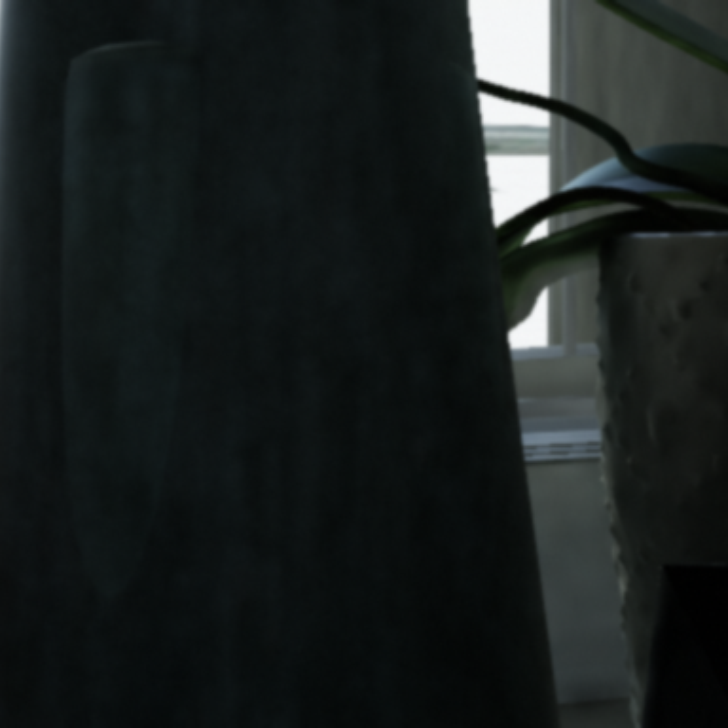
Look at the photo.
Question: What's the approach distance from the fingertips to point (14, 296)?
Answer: 2 cm

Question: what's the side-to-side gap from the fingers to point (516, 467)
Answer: right: 3 cm

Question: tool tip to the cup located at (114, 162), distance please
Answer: 5 cm

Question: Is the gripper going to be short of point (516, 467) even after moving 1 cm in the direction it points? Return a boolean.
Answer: true

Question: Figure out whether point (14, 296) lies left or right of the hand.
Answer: left

